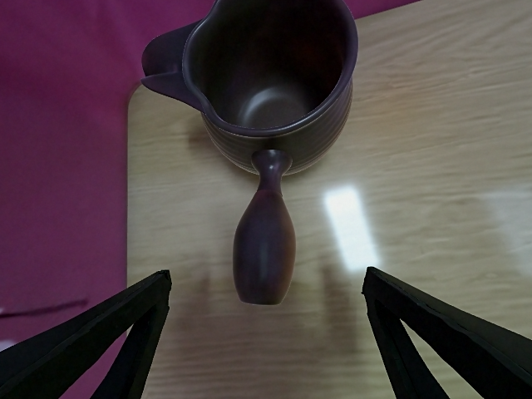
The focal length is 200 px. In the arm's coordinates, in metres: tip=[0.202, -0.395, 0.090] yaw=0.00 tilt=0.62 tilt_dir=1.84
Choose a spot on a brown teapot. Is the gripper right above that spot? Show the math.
Brown teapot: at (285, 79)
Spot straight below the gripper: (273, 271)
Gap right in the picture ≈ 0.007 m
Gap up in the picture ≈ 0.159 m
Picture right, in the arm's axes = (cos(yaw), sin(yaw)) = (cos(0.00), sin(0.00)) = (1.000, 0.000)
Picture up, in the arm's axes = (-sin(yaw), cos(yaw)) = (0.000, 1.000)
Move = gap right × picture right + gap up × picture up = 0.007 × (1.000, 0.000) + 0.159 × (0.000, 1.000) = (0.007, 0.159) m
New position = tip + move = (0.202, -0.395) + (0.007, 0.159) = (0.209, -0.236) m
Distance to move = √(0.007² + 0.159²) = 0.159 m
Lined up (within 0.02 m)? 0.159 ≥ 0.02, so no
